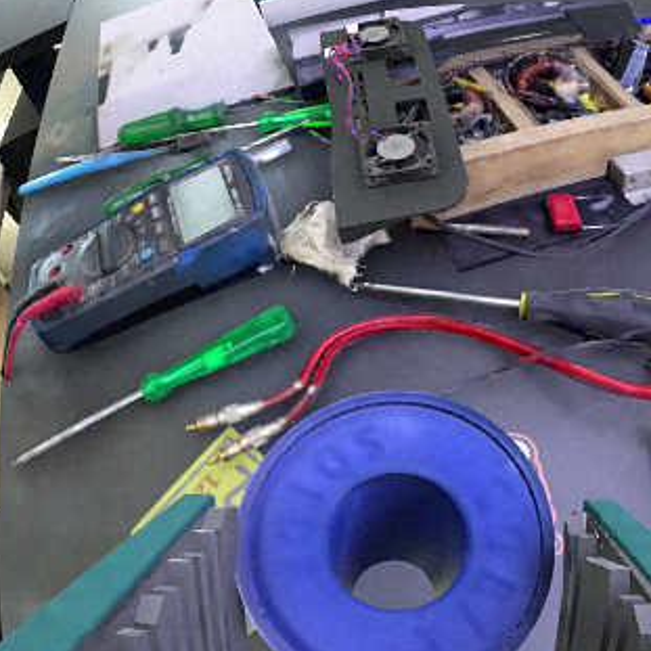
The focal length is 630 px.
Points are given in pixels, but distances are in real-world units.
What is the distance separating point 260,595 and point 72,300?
330 mm

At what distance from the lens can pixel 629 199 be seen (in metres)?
0.37

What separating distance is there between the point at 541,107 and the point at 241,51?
29.7 centimetres

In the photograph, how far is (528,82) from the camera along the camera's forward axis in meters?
0.38

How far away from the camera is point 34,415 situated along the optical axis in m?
0.37

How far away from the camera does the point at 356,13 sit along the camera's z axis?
22.63 inches

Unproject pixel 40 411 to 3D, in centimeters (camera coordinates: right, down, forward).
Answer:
(-18.3, 4.8, 37.5)

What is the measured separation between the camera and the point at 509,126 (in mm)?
376

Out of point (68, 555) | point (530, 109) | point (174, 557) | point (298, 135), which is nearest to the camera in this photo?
point (174, 557)

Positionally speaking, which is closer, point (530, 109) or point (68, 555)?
point (68, 555)

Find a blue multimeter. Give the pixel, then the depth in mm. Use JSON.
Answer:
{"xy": [93, 273], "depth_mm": 376}

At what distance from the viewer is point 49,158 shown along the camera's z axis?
0.54 metres

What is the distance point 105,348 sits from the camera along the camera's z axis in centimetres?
39.0

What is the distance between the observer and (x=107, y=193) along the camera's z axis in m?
0.48

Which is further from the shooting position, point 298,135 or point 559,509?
point 298,135

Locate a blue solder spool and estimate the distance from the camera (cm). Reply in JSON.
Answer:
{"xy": [492, 507], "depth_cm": 7.3}

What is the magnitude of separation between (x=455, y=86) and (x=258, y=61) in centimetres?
21.2

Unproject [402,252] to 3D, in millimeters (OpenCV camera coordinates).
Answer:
(47, -45, 384)

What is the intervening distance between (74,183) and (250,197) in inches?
8.68
